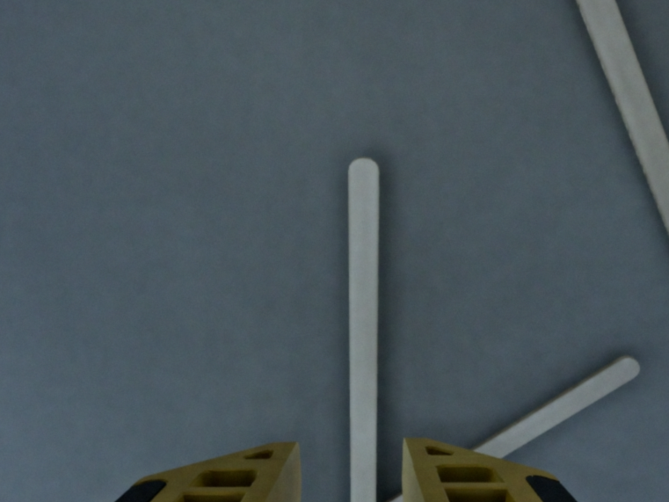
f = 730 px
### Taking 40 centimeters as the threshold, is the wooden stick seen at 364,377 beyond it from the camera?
Nope

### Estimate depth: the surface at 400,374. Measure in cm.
17.3 centimeters

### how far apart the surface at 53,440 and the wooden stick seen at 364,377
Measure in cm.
8.0 centimeters

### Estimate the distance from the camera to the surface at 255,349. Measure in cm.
17.2 centimeters

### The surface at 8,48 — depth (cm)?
14.8 centimeters

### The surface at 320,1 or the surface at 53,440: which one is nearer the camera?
The surface at 320,1

